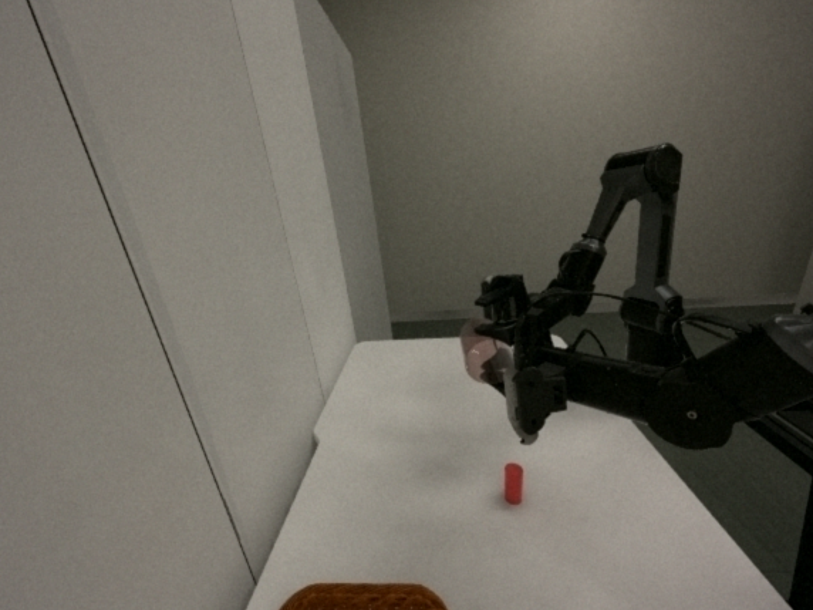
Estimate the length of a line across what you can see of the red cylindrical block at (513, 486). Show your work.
True span ≈ 6.4 cm
Edges: (513, 463), (513, 504)
Span in the image = 504 − 463 = 41 px
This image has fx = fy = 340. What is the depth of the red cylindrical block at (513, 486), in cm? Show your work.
Distance = focal length × true span / span in the image = 340 × 6.4 / 41 = 53.1 cm
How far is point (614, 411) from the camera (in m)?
0.337
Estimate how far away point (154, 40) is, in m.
0.411
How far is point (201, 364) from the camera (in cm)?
44.0
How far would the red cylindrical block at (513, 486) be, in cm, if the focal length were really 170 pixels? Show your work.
Distance = focal length × true span / span in the image = 170 × 6.4 / 41 = 26.5 cm
